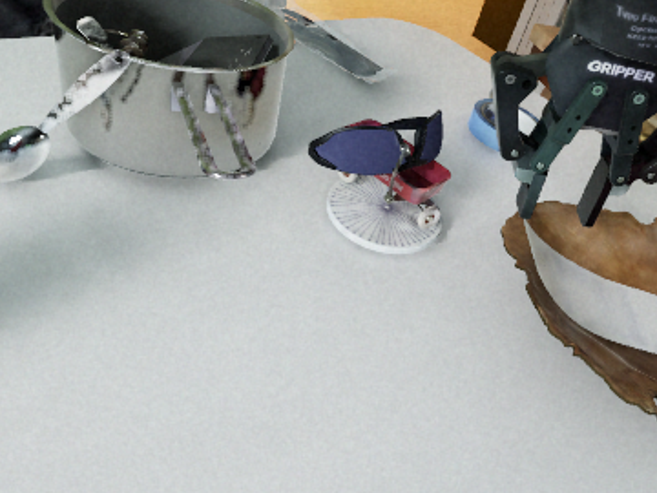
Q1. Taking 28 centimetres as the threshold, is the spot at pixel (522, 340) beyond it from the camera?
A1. Yes

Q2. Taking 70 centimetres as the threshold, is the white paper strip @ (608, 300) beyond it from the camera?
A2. No

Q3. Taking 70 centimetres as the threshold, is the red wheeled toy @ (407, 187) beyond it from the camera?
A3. No

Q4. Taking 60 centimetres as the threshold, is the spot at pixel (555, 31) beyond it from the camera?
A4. Yes

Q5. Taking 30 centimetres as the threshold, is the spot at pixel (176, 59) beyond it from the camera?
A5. Yes

